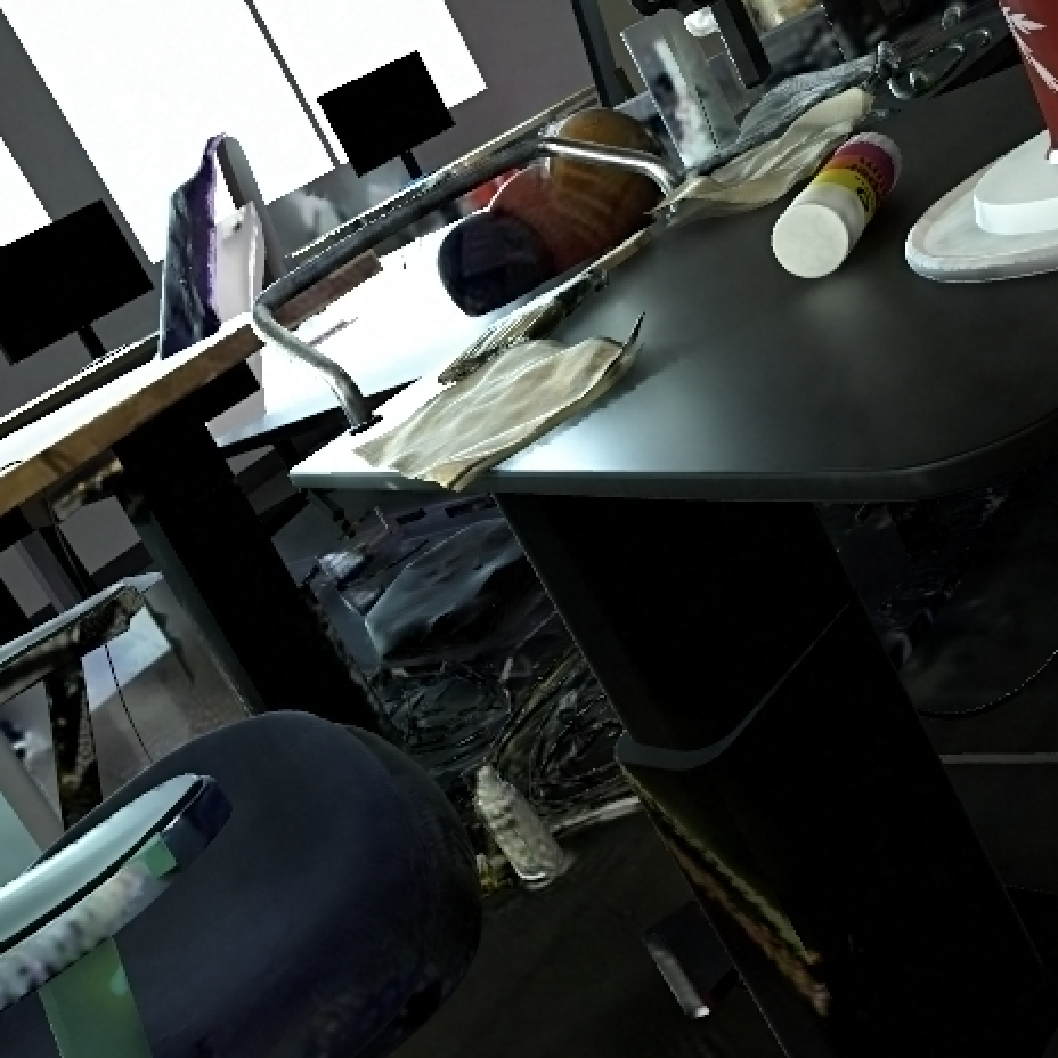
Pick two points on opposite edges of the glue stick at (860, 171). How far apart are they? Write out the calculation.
Physical size ~ 2.8 cm
Endpoints: (835, 153), (889, 191)
Size in the image = sqrt((889 - 835)**2 + (191 - 153)**2) = 66 px
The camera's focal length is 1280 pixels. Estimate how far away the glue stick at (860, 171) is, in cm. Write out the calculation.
Distance = focal length * physical size / size in the image = 1280 * 2.8 / 66 = 54.3 cm
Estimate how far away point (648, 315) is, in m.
0.61
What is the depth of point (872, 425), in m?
0.33
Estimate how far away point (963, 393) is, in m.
0.32
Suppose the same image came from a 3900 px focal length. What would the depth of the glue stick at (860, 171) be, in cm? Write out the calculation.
Distance = focal length * physical size / size in the image = 3900 * 2.8 / 66 = 165.5 cm
